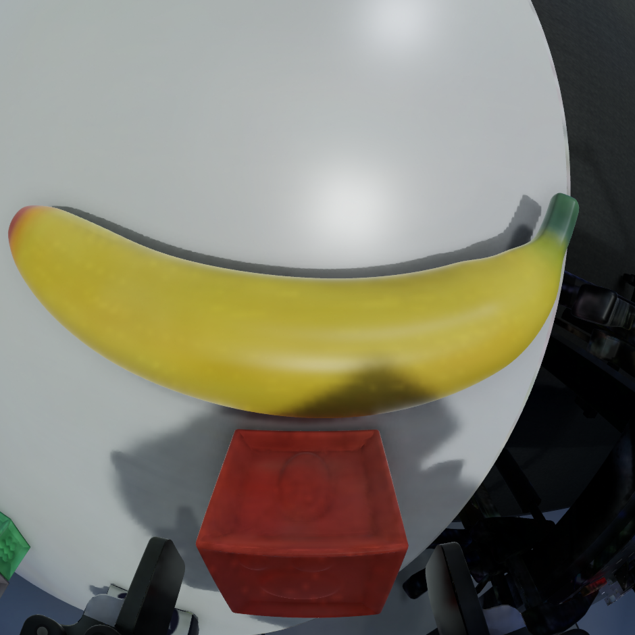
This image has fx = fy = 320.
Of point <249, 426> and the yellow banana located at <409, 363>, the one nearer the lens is the yellow banana located at <409, 363>.
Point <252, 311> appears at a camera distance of 66 millimeters.
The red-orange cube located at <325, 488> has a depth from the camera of 88 millimeters.
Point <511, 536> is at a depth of 194 millimeters.
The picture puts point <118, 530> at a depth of 143 millimeters.
